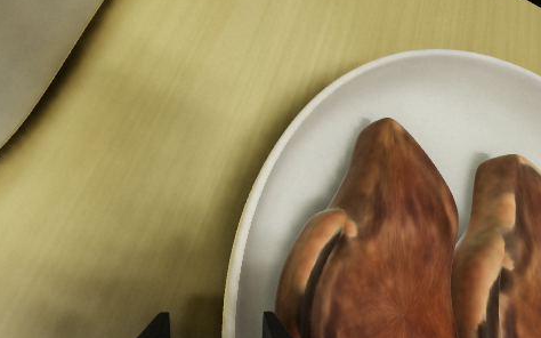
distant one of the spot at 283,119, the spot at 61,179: The spot at 283,119.
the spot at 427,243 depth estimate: 125 mm.
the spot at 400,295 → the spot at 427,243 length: 23 mm.
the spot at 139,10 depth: 133 mm.
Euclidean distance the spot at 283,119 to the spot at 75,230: 96 mm.
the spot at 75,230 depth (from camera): 105 mm.
